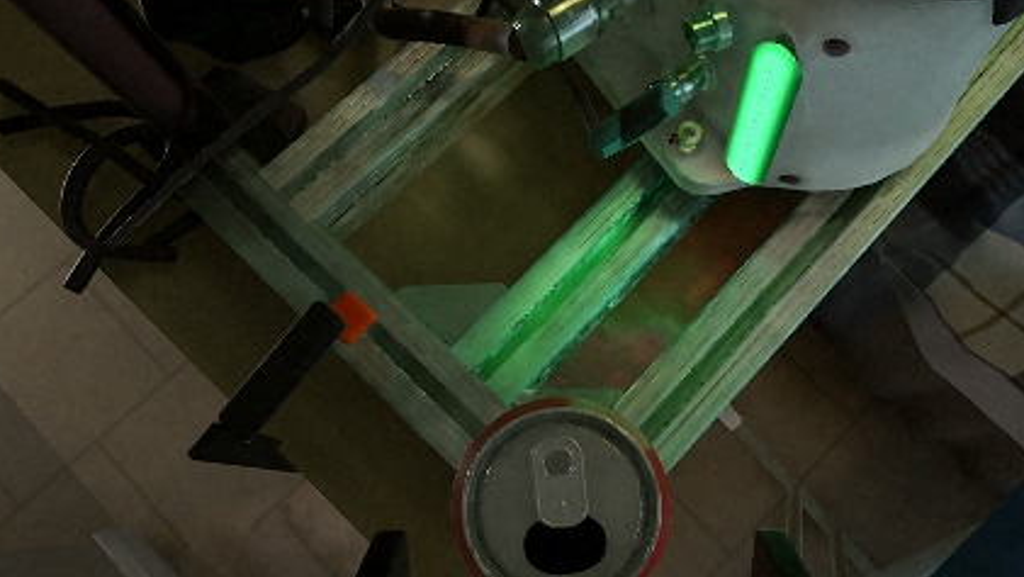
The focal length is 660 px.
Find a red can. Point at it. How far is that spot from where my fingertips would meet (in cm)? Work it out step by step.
Where the fingertips would meet: pixel (580, 533), depth ≈ 17.5 cm
Red can: pixel (584, 490), depth ≈ 17.7 cm
Ahead = object depth - fingertip depth = 17.7 - 17.5 = 0.2 cm
Right of the fingertips ≈ 0.1 cm
Down from the fingertips ≈ -1.1 cm
Distance = √(ahead² + right² + down²) = √(0.2² + 0.1² + (-1.1)²) = 1.1 cm
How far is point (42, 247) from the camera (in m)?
1.193
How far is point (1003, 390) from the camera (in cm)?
82.0
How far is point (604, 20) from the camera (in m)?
0.264
